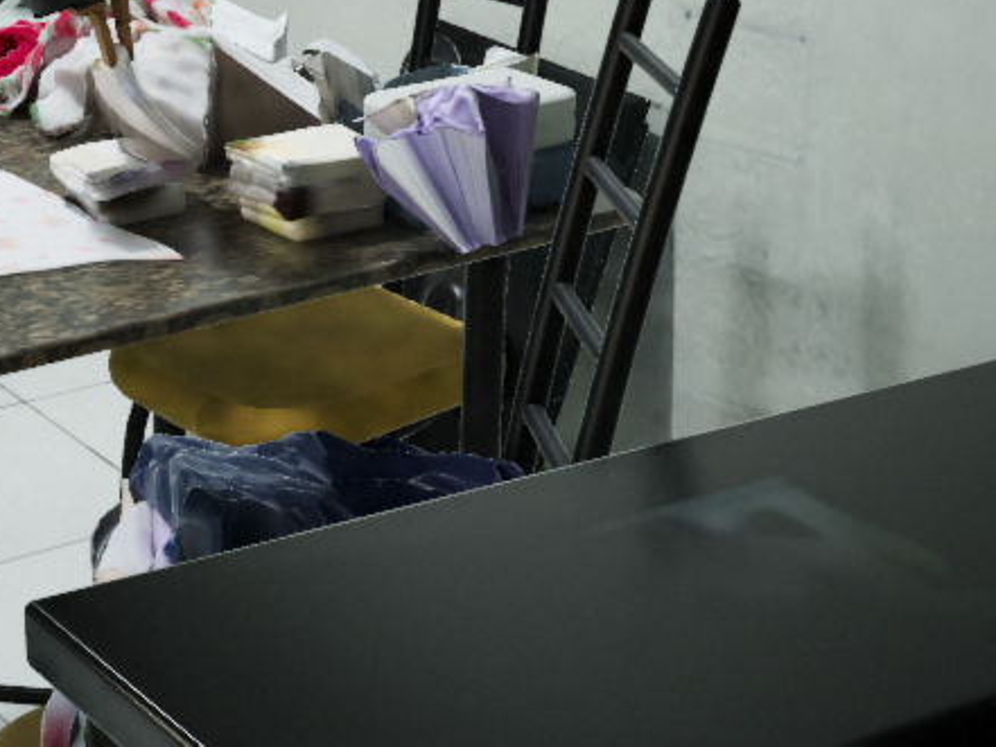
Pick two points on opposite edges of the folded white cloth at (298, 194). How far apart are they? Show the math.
Actual size ~ 13.1 cm
Opposite edges: (228, 189), (379, 201)
Apparent size = sqrt((379 - 228)**2 + (201 - 189)**2) = 151 px
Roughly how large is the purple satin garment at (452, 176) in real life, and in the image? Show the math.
Actual size ~ 14.2 cm
Opposite edges: (442, 85), (462, 252)
Apparent size = sqrt((462 - 442)**2 + (252 - 85)**2) = 168 px
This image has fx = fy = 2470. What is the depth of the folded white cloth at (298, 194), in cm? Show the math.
Distance = focal length * actual size / apparent size = 2470 * 13.1 / 151 = 214.3 cm
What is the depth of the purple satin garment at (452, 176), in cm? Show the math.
Distance = focal length * actual size / apparent size = 2470 * 14.2 / 168 = 208.8 cm
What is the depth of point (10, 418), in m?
3.651
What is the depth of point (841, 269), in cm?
278.3
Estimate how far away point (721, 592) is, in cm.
121.2
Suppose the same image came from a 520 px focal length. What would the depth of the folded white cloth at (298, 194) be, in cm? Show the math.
Distance = focal length * actual size / apparent size = 520 * 13.1 / 151 = 45.1 cm
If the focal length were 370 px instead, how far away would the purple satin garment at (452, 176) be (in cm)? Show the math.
Distance = focal length * actual size / apparent size = 370 * 14.2 / 168 = 31.3 cm
